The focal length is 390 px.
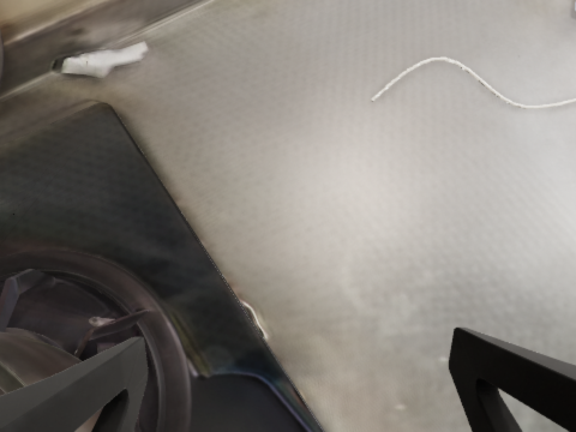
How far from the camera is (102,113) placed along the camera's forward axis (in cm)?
37.1

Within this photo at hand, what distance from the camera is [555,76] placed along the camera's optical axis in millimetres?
424

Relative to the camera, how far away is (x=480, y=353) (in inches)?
3.85

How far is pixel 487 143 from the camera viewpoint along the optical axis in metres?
0.391

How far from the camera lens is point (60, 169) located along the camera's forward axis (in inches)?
13.72

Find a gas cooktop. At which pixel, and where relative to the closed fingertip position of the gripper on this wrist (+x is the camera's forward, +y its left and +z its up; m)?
(239, 381), offset (0.183, 0.041, -0.088)

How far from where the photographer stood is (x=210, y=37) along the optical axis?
1.377ft

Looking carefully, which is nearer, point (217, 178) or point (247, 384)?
point (247, 384)

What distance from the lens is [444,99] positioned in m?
0.407

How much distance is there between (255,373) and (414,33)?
0.392 meters

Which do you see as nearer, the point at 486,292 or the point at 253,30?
the point at 486,292

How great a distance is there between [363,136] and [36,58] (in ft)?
1.080

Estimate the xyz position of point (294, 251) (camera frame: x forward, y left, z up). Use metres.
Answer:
(0.342, -0.006, -0.031)

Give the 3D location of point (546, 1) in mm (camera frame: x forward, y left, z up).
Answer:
(462, -302, 251)

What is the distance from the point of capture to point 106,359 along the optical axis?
87mm

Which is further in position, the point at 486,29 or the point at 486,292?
the point at 486,29

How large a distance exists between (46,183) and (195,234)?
0.480 ft

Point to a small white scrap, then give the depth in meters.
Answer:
(115,57), 0.393 meters

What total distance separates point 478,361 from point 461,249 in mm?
275
